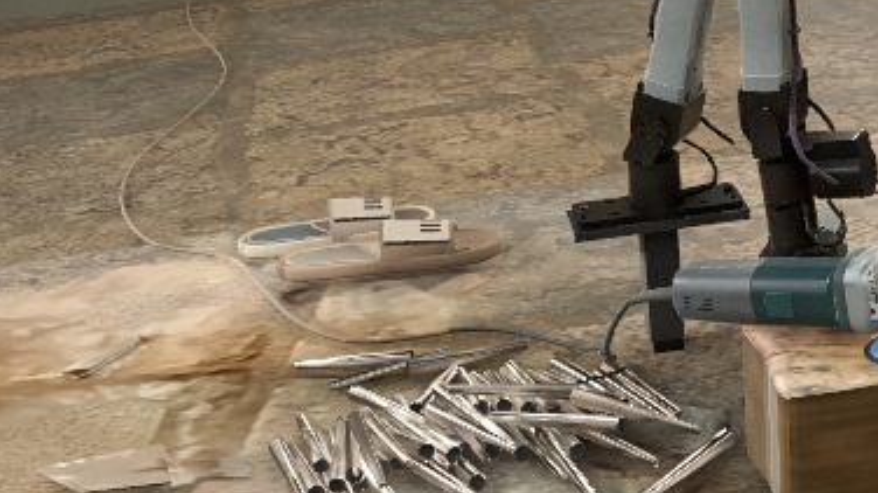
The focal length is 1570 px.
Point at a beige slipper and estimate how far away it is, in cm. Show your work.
Location: (407, 237)
Edge pixels: (278, 257), (501, 236)
Span in the image = sqrt((501 - 278)**2 + (257 - 236)**2) = 224 px
True span ~ 33.9 cm
Depth = focal length * true span / span in the image = 1570 * 33.9 / 224 = 237.6 cm
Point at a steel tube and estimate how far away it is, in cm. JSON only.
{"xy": [687, 466], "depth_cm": 165.3}
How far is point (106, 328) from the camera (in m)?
2.27
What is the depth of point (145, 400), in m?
2.02
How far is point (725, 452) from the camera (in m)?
1.70
